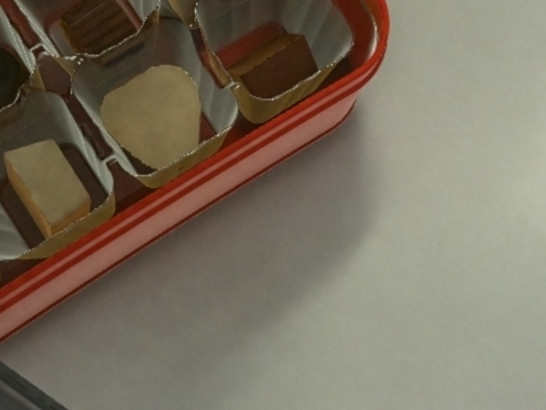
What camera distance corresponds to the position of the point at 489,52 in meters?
0.284

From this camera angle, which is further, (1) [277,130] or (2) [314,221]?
(2) [314,221]

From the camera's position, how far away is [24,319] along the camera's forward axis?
24.9 centimetres

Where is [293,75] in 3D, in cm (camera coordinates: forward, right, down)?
(25.1, 0.7, -4.3)

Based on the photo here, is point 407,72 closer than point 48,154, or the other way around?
point 48,154

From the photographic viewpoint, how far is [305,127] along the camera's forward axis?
23.8 cm

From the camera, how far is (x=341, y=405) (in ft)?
0.851

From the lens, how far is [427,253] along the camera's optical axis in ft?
0.885

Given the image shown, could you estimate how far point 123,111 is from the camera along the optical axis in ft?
0.814

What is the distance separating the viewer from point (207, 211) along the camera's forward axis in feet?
0.873

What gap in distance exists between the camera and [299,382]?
0.259m

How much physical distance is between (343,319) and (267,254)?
0.034 m

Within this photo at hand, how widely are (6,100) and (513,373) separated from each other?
192 mm

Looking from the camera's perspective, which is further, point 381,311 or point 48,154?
point 381,311

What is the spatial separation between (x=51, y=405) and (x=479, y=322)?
15.4 cm

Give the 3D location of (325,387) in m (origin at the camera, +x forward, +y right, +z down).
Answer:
(0.260, 0.017, 0.060)

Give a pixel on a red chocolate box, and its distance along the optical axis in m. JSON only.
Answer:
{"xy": [230, 163], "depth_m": 0.218}
